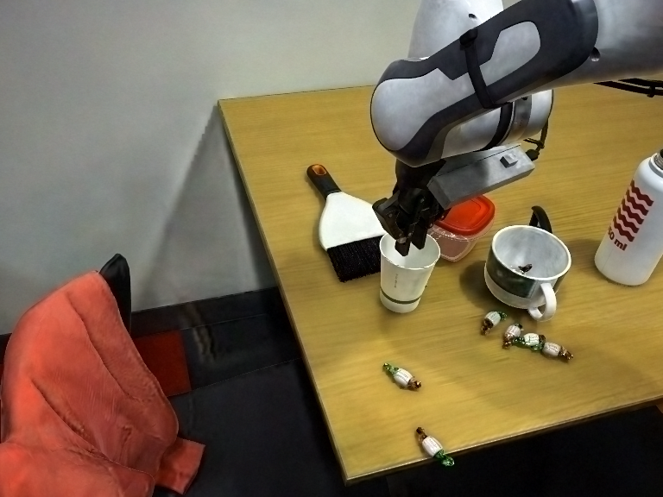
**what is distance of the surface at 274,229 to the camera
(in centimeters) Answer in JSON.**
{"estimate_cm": 110.1}

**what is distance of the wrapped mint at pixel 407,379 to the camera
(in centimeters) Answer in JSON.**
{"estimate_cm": 87.3}

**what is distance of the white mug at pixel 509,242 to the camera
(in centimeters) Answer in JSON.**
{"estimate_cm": 103.3}

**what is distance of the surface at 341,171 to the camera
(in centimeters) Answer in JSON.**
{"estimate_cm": 123.9}

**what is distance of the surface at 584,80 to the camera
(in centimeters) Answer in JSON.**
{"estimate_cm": 45.0}

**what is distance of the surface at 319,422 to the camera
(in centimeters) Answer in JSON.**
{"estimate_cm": 112.4}

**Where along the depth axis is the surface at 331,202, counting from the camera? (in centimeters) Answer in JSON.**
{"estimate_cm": 112.0}

